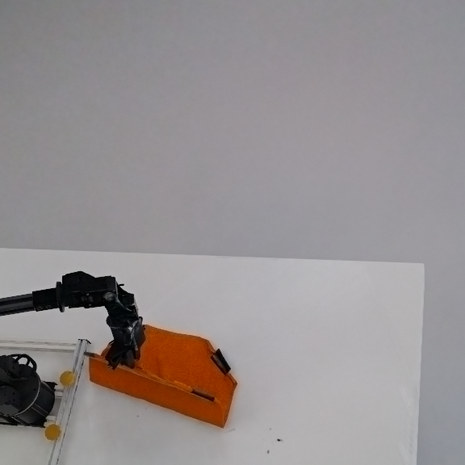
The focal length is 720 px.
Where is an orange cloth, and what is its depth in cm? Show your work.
Position in the image: (187, 370)
Edge pixels: (149, 402), (174, 332)
Span in pixels = √((174 − 149)² + (402 − 332)²) = 74 px
Physical span ≈ 14.7 cm
Depth = focal length × physical span ÷ span in pixels = 720 × 14.7 ÷ 74 = 143.0 cm
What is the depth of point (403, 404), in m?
1.216
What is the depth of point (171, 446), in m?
1.291
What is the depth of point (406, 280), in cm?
133.0
